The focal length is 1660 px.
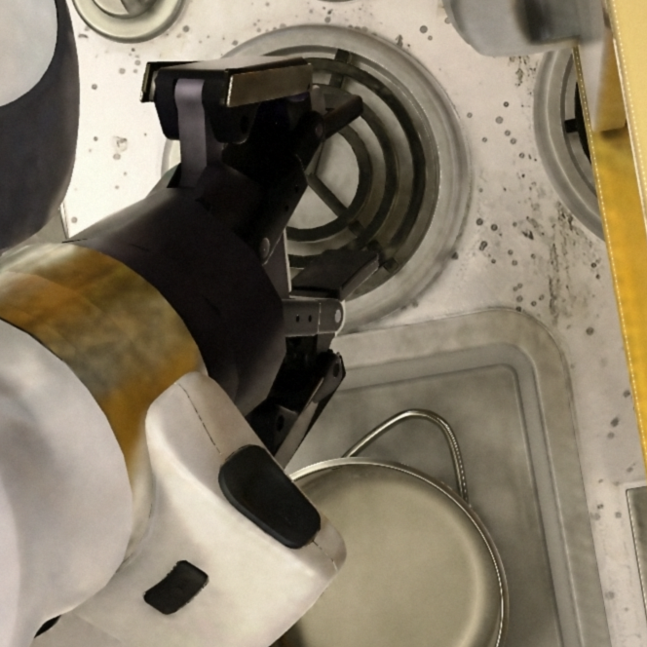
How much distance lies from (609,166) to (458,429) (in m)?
0.330

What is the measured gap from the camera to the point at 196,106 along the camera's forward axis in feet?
1.662

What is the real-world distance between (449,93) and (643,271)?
271 mm

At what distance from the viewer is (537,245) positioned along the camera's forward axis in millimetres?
716

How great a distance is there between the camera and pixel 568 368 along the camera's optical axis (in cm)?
71.4

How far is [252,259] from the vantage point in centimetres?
48.8

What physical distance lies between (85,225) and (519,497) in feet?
0.781

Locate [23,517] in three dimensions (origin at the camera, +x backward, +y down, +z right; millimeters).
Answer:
(-378, 44, -68)

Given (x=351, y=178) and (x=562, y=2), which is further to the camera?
(x=351, y=178)

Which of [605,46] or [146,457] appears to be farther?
[146,457]

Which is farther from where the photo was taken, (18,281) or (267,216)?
(267,216)

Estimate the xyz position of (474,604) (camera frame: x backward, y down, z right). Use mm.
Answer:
(-782, 132, 71)

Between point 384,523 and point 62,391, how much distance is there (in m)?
0.407

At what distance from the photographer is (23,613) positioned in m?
0.378

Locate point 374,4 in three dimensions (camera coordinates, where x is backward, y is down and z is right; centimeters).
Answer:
(-72.9, -14.0, 2.2)

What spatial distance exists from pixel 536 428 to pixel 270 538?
325 millimetres

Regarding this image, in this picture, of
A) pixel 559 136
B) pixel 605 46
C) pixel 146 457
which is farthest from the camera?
pixel 559 136

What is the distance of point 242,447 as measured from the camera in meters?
0.441

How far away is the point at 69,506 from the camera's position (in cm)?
39.6

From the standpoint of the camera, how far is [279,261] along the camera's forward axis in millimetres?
546

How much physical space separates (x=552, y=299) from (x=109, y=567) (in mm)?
341

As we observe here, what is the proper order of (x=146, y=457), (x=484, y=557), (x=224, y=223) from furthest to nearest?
1. (x=484, y=557)
2. (x=224, y=223)
3. (x=146, y=457)

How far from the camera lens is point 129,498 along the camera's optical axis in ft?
1.355
